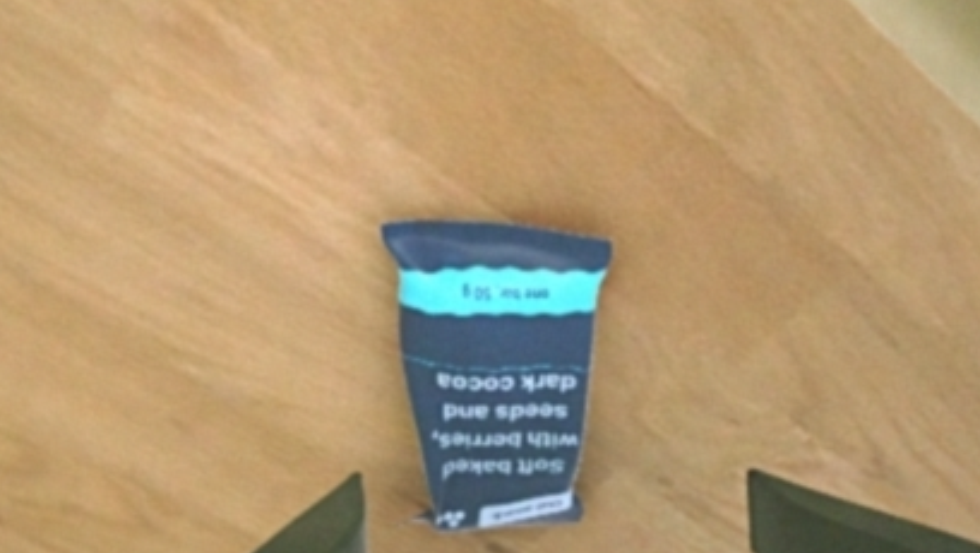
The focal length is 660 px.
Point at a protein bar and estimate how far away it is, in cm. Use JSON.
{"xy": [474, 414], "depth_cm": 19.8}
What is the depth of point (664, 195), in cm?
18.6
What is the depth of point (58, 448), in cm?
22.5
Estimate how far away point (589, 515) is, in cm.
23.7
